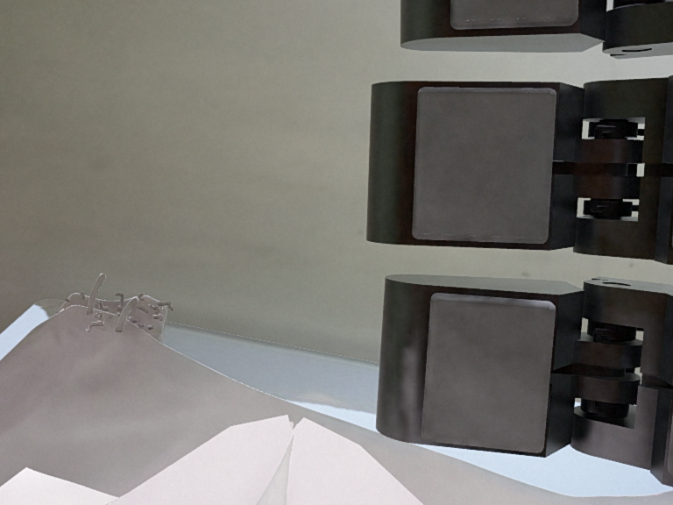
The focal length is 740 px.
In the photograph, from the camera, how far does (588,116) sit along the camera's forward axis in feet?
0.446

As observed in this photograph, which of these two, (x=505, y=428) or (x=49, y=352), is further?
(x=49, y=352)

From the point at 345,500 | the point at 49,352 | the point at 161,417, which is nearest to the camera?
the point at 345,500

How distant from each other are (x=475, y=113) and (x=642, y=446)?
0.213 feet

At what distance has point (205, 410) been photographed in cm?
29.7

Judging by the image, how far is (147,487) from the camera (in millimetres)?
116

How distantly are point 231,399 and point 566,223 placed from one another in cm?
20.5

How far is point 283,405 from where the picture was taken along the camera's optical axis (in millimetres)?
312

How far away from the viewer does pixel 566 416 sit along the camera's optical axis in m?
0.136

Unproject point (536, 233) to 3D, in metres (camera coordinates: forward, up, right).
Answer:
(0.127, 0.003, 0.034)

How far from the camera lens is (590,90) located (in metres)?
0.135

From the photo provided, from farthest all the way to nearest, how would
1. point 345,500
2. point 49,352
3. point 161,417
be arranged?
point 49,352
point 161,417
point 345,500

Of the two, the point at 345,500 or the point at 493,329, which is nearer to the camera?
the point at 345,500

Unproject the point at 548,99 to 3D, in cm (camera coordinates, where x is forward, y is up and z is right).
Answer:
(12.5, 2.5, 3.5)

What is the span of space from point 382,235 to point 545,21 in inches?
1.75

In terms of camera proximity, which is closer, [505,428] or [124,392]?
[505,428]

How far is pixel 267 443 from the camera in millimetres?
110

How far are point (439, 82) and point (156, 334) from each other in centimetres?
24.2

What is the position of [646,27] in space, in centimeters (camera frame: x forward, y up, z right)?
(12.6, 3.8, 5.2)

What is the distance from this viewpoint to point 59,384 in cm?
29.9

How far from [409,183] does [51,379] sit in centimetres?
22.4

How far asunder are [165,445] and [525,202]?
19.6 cm

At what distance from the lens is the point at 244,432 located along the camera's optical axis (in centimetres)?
11.4
